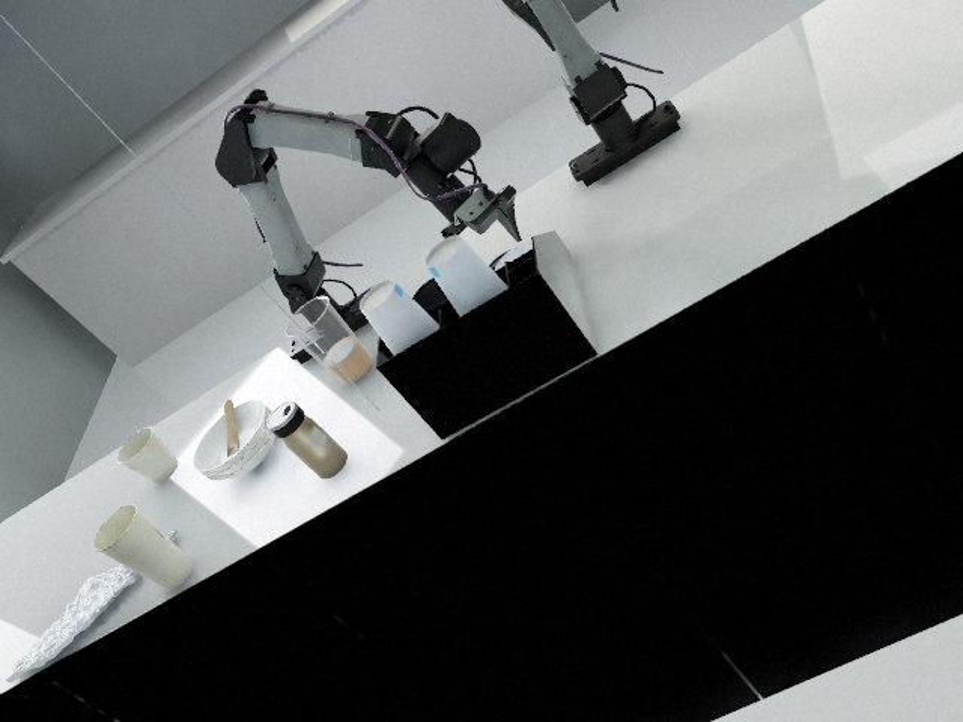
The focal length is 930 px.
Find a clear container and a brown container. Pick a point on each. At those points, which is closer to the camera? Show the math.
Clear container: pixel (310, 319), depth ≈ 158.2 cm
Brown container: pixel (325, 452), depth ≈ 138.6 cm
Compare the depths: 138.6 < 158.2
Closer to the camera: brown container
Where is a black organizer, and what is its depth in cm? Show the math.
Location: (528, 354)
Edges: (406, 400), (579, 286)
Span in the image = sqrt((579 - 406)^2 + (400 - 286)^2) = 207 px
Real span ≈ 29.5 cm
Distance from the camera = focal length * real span / span in the image = 930 * 29.5 / 207 = 132.5 cm
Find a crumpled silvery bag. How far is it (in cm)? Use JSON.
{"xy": [94, 594], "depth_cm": 155.5}
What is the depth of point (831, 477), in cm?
139.0
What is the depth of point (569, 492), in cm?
136.8
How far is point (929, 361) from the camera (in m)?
1.277
